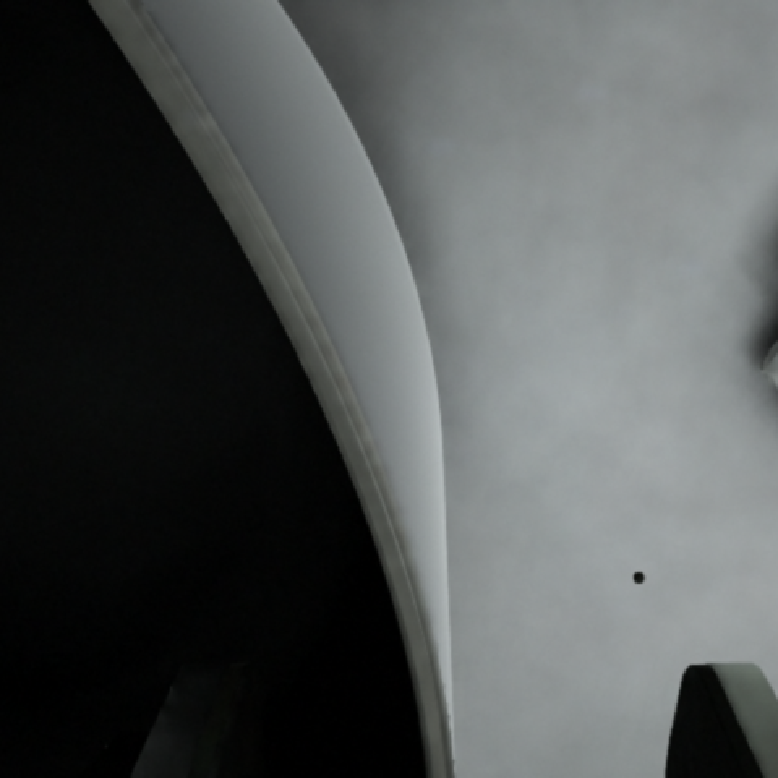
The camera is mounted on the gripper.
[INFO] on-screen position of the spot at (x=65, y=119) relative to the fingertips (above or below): above
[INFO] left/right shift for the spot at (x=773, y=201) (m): right 0.064
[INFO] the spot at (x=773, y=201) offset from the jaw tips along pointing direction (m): 0.084
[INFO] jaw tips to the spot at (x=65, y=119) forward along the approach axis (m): 0.078
